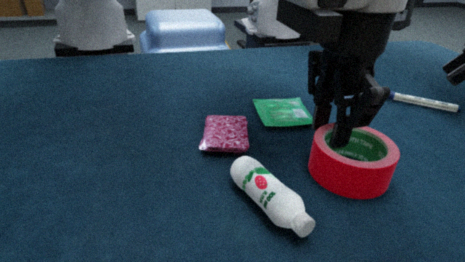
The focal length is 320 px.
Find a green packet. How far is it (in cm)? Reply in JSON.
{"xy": [295, 109], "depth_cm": 54.6}
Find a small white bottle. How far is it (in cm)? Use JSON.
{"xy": [289, 206], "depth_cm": 31.5}
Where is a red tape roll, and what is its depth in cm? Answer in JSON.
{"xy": [368, 183], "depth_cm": 36.4}
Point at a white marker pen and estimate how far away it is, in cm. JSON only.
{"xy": [400, 97], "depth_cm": 60.2}
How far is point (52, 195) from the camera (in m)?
0.361
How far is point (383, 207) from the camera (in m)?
0.370
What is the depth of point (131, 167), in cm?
40.8
